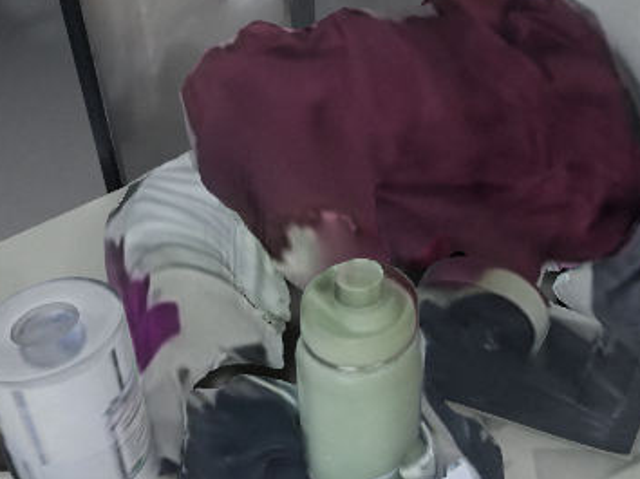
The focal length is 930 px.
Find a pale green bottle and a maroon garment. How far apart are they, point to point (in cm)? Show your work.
Pale green bottle: pixel (358, 452), depth ≈ 56.6 cm
Maroon garment: pixel (548, 105), depth ≈ 77.7 cm
Offset in the image plane ≈ 29.7 cm
Depth offset = 77.7 − 56.6 = 21.1 cm
Distance = √(offset in the image plane² + depth offset²) = √(29.7² + 21.1²) = 36.4 cm
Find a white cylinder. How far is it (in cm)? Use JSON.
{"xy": [93, 440], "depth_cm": 57.9}
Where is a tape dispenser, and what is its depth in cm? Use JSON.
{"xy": [474, 353], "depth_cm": 65.7}
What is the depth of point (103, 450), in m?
0.591
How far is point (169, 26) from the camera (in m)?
1.122
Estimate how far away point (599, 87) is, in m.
0.801
